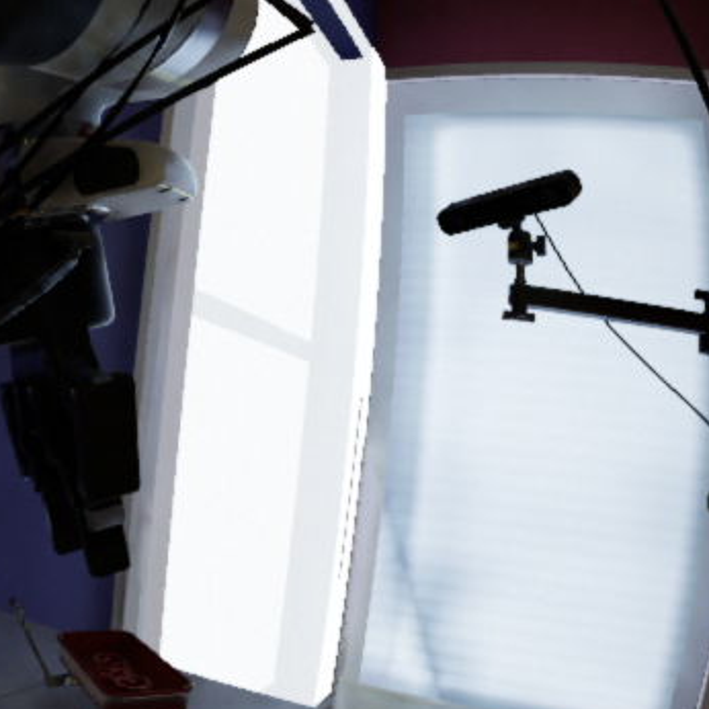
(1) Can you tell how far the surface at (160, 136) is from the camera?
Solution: 899 millimetres.
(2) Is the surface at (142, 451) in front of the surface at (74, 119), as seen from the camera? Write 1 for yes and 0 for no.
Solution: 0
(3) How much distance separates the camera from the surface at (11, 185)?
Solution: 268 millimetres.
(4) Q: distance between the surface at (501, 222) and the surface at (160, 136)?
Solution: 492 millimetres.
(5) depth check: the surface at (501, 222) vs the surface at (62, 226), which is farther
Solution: The surface at (501, 222).
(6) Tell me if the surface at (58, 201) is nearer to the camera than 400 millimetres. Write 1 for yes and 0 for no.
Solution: 1
